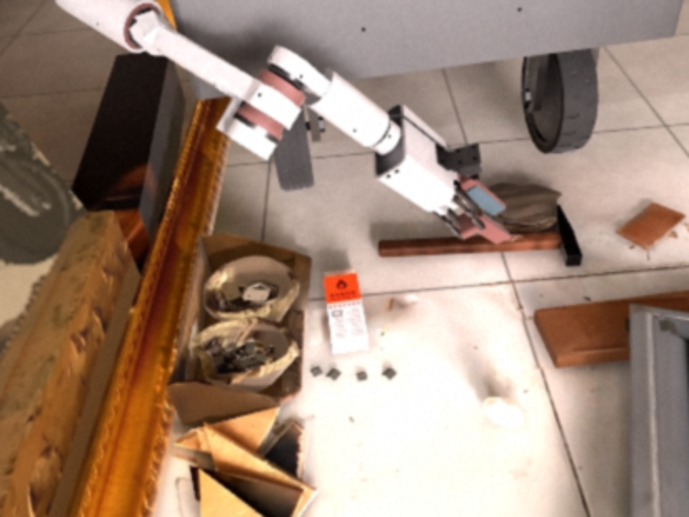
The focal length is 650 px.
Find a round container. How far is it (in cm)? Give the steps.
Position in the image: (244, 272)
Edge pixels: (205, 288), (298, 288)
Size in pixels = 298 − 205 = 93 px
True size ≈ 10.5 cm
Depth = focal length × true size ÷ size in pixels = 650 × 10.5 ÷ 93 = 73.4 cm
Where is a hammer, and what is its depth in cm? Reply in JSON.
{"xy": [431, 247], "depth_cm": 79.7}
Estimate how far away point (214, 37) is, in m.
0.674
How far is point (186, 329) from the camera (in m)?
0.673
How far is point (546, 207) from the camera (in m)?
0.840
